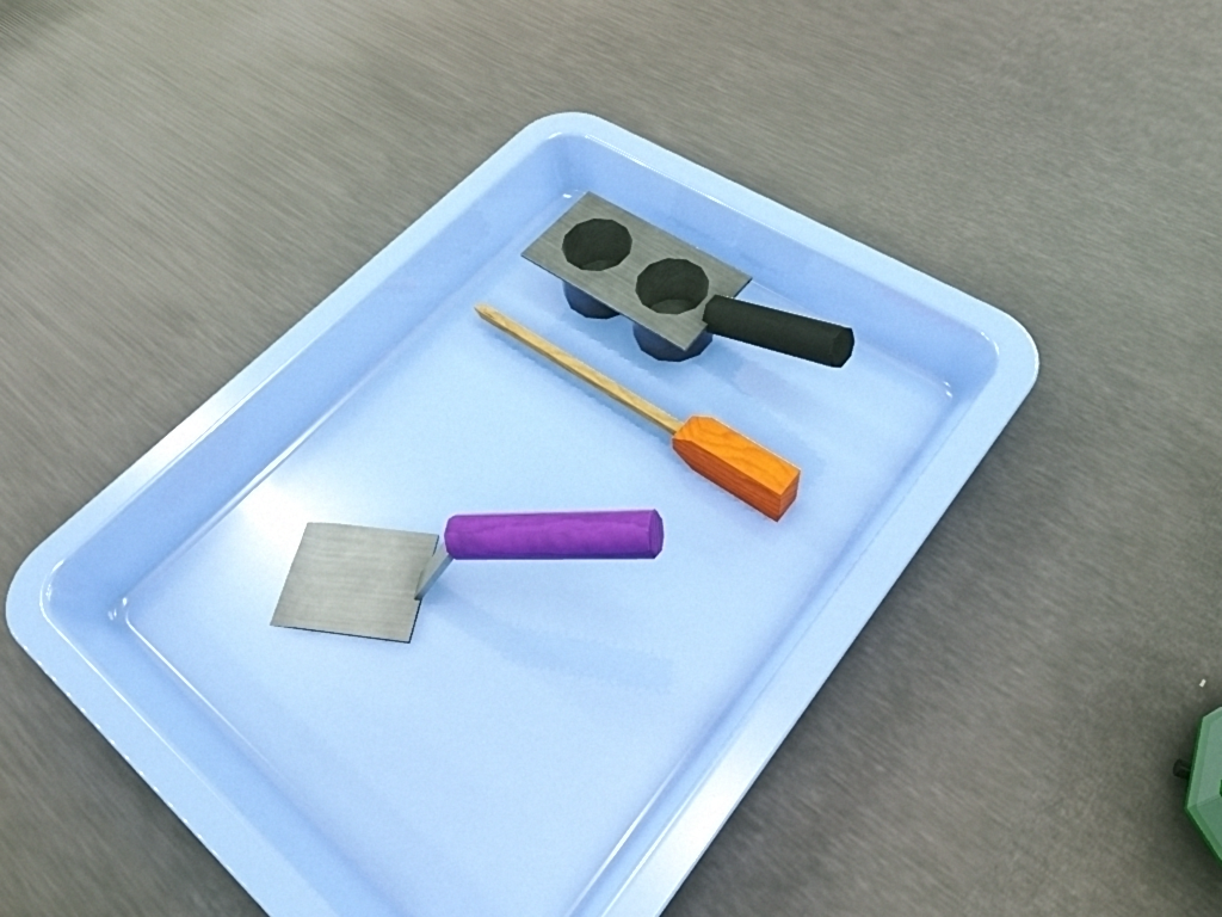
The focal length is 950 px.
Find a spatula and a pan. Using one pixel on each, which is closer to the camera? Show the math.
Spatula: pixel (339, 576), depth: about 37.8 cm
Pan: pixel (610, 265), depth: about 44.8 cm
Comparison: 37.8 < 44.8
Closer: spatula
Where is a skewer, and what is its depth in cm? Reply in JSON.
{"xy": [708, 443], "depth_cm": 37.2}
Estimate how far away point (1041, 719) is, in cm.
33.1
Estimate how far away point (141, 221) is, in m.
0.501
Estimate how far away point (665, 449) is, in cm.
39.9
